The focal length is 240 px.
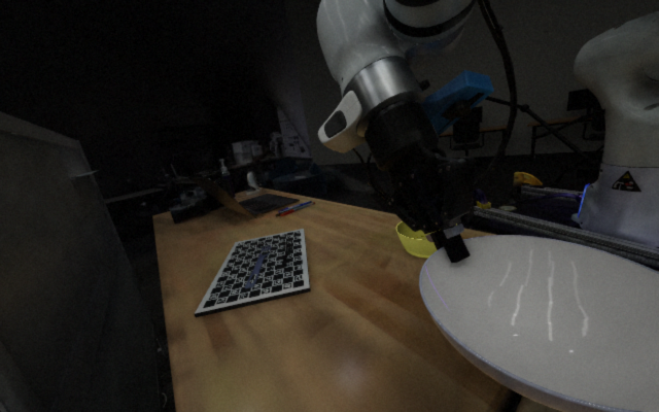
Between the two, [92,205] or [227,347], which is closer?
[227,347]

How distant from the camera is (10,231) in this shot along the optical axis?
15.52 inches

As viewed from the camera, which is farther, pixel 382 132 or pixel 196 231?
pixel 196 231

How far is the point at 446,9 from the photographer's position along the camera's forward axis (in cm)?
23.7

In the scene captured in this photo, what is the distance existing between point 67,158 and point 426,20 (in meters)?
1.20

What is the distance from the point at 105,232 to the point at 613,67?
1619 millimetres

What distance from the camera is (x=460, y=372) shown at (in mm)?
258

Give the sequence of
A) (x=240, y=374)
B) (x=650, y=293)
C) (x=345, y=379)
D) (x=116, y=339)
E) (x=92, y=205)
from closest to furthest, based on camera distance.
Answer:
(x=650, y=293), (x=345, y=379), (x=240, y=374), (x=116, y=339), (x=92, y=205)

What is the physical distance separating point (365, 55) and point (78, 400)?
69.8 centimetres

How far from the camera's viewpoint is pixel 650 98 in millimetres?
422

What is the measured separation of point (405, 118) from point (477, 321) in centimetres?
21.6

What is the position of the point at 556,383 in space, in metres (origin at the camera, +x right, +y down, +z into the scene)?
(0.170, 0.133, 0.183)

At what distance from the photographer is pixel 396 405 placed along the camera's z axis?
238 mm

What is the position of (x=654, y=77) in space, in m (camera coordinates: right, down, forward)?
(0.543, -0.214, 0.407)

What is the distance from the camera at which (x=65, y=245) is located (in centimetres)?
58.4

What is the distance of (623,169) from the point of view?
447 mm

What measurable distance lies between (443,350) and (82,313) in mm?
740

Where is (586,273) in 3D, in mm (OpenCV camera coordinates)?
(234, 62, 222)

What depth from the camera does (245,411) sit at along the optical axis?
0.26m

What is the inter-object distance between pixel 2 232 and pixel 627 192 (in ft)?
3.46

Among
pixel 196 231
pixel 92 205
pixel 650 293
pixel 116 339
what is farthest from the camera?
pixel 92 205

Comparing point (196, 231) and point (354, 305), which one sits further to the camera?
point (196, 231)

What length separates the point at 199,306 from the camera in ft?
1.42
